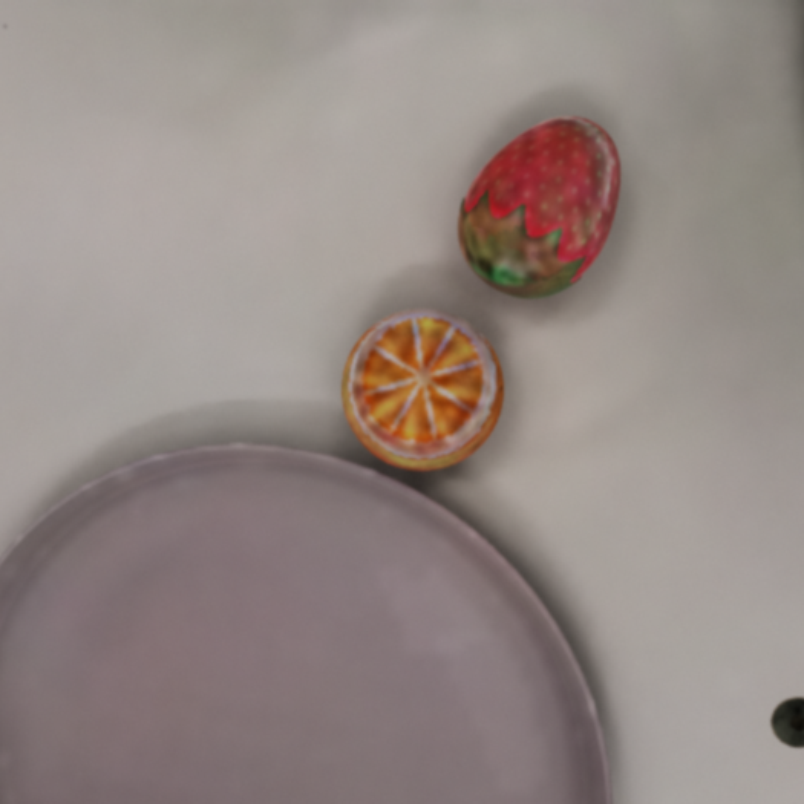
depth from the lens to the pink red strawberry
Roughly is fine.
~8 inches

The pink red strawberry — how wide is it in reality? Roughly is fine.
~2 inches

